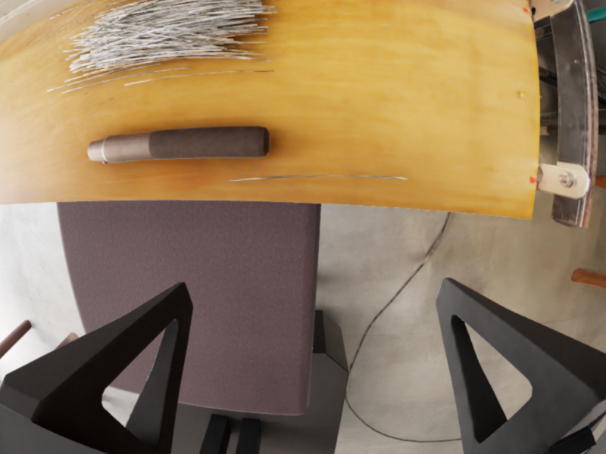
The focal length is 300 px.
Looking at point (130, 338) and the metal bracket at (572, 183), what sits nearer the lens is point (130, 338).
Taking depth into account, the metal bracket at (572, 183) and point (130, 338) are 7.3 in apart.
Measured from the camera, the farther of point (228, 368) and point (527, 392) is point (527, 392).
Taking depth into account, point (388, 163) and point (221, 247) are 9.9 in apart.
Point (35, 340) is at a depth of 39.4 in.
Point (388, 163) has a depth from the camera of 5.1 in.
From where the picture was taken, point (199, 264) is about 13.5 in away.
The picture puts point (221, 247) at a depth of 13.3 in.
